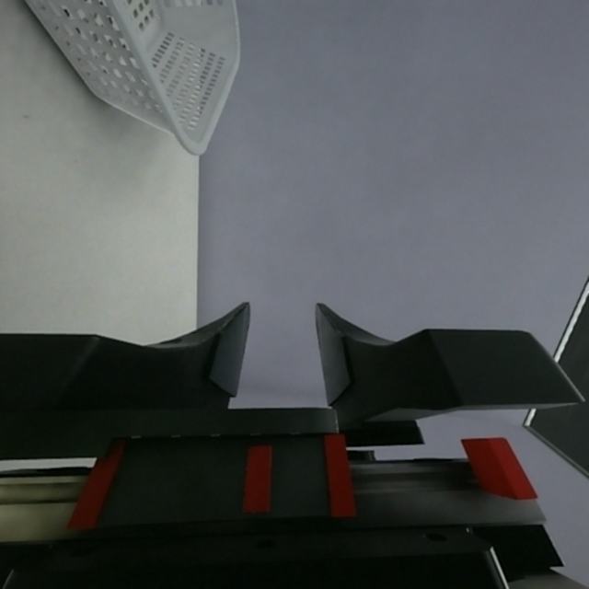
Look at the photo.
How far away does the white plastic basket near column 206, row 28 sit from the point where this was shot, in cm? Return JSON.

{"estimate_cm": 29.1}

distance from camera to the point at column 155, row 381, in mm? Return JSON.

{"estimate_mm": 50}

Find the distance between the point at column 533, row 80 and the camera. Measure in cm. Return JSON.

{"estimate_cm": 37.4}

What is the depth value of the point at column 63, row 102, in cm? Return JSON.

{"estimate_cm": 19.2}

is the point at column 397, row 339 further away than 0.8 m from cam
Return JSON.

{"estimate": false}

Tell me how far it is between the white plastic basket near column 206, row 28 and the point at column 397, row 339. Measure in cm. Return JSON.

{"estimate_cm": 66.8}

